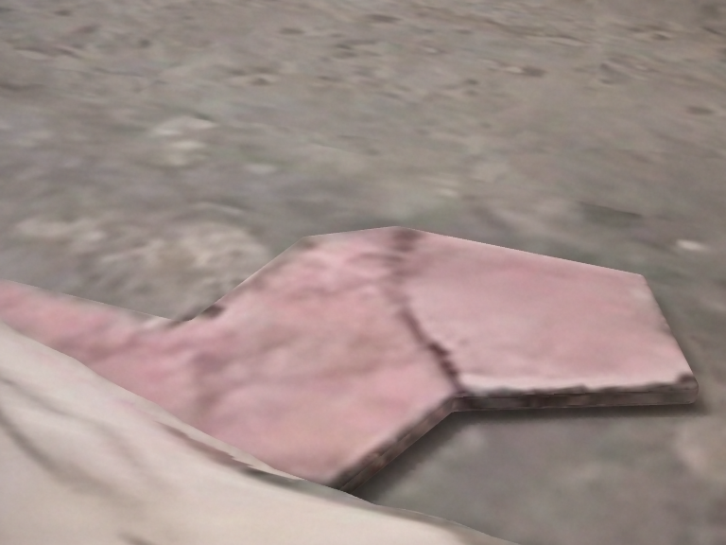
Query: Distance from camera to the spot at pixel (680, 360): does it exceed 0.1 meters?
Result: yes
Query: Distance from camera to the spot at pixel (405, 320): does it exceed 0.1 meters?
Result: yes
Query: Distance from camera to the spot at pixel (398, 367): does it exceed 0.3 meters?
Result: no
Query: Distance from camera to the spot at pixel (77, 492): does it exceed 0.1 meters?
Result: yes
